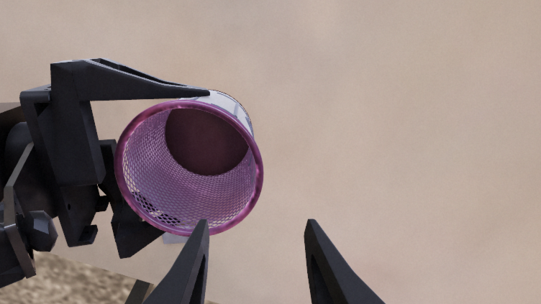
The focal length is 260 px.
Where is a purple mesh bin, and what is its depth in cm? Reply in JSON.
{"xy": [208, 134], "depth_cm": 24.5}
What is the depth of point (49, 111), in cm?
14.1
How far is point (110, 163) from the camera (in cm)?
20.4
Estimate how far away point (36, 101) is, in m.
0.137
